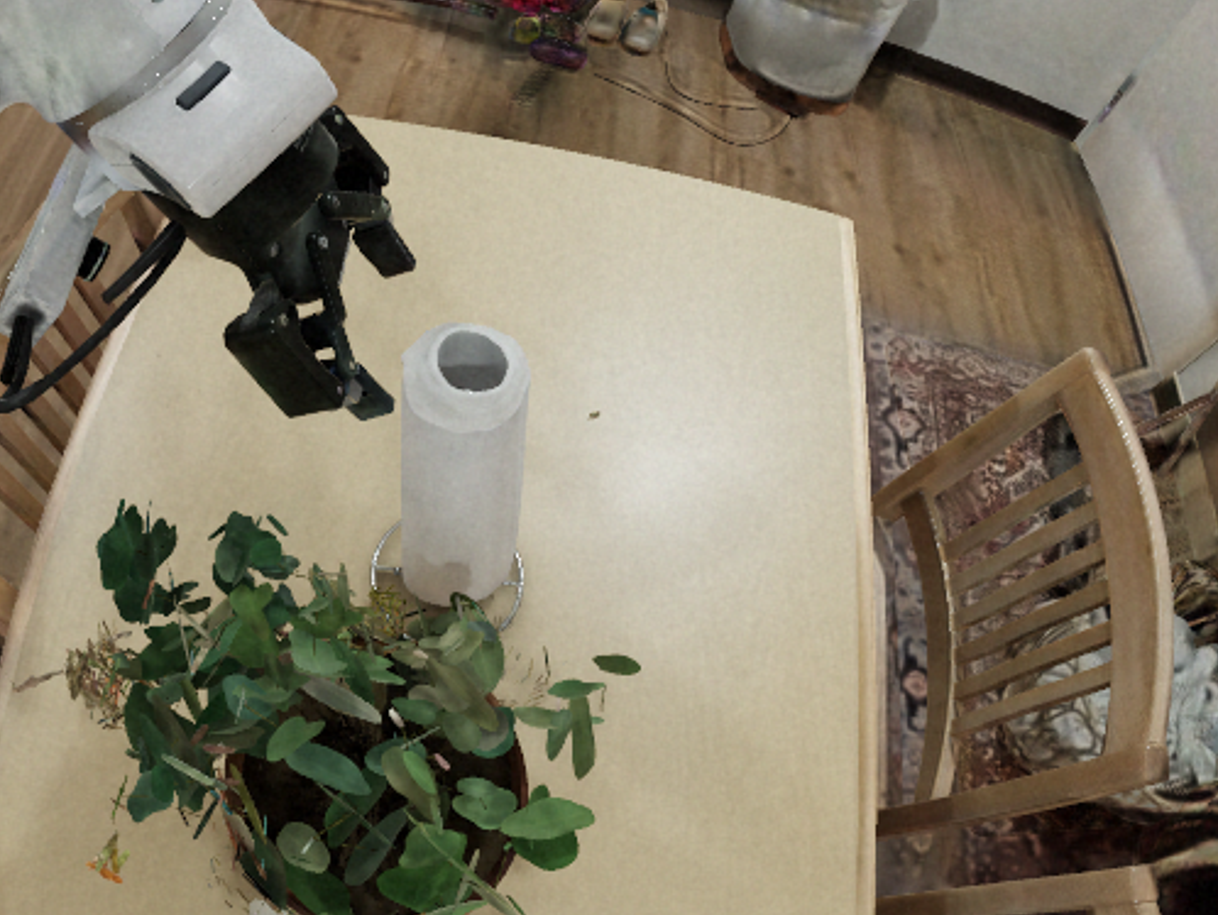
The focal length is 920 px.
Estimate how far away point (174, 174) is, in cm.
24.5
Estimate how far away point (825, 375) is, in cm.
92.6
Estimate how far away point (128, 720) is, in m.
0.47
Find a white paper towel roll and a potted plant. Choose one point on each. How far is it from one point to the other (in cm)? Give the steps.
White paper towel roll: at (463, 468), depth ~ 52.2 cm
Potted plant: at (392, 730), depth ~ 60.7 cm
Offset in the image plane ~ 18.5 cm
Depth offset = 60.7 - 52.2 = 8.5 cm
Distance = sqrt(offset in the image plane**2 + depth offset**2) = sqrt(18.5**2 + 8.5**2) = 20.4 cm
